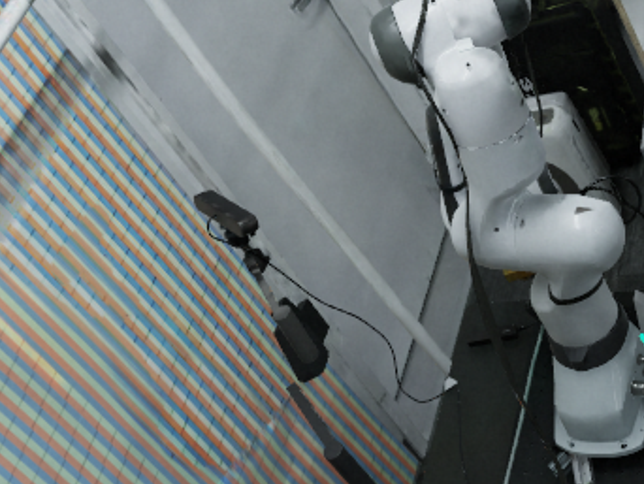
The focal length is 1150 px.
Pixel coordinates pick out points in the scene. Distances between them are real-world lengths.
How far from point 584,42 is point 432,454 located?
5.379 feet

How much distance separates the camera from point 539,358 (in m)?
1.996

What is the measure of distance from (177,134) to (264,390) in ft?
1.893

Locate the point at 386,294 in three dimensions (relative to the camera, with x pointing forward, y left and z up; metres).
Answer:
(2.503, -0.139, -0.113)

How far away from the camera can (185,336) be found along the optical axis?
2282 millimetres

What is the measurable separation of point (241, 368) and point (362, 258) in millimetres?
341

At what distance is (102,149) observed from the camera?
7.007 feet

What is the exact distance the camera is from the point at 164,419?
87.02 inches

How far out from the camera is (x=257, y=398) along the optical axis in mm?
2454

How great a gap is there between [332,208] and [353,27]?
0.550m

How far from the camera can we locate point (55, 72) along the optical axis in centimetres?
205.2

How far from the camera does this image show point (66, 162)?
2.056 metres

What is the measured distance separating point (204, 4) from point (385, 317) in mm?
1079

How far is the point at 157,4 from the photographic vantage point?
6.617 ft

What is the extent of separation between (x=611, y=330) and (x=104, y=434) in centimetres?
91.2

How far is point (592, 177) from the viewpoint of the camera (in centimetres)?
319.4

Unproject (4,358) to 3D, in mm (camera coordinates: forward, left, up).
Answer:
(1900, 525, -193)

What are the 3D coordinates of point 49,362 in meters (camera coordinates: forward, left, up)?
(1.981, 0.469, -0.208)
